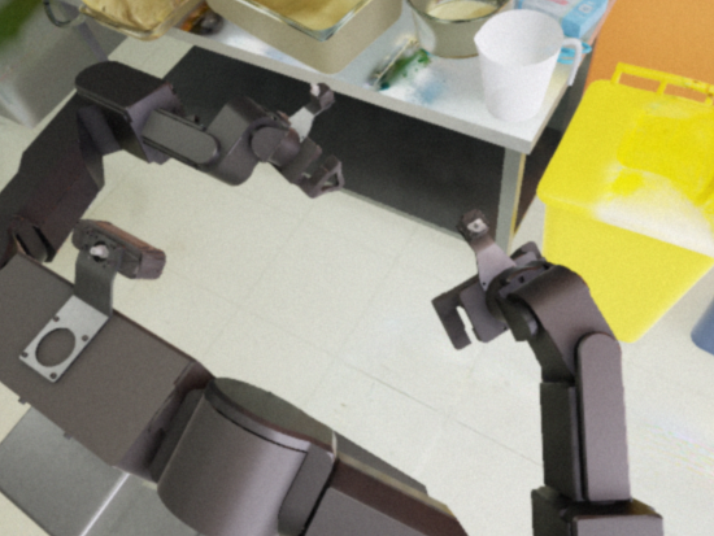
What is the true 3D distance from the yellow bin seen at (696, 164) to the white plastic jug seen at (519, 79)?

52.8 centimetres

distance from pixel (242, 5) to pixel (200, 380)?

105.2 centimetres

Quick one: depth of pixel (213, 151)?

74.9 centimetres

Work out how far the white plastic jug seen at (519, 79) is from the camera's viewpoint.

105.9 centimetres

Where along the depth axis is the yellow bin seen at (696, 164), counting from the camera?

130.2 centimetres

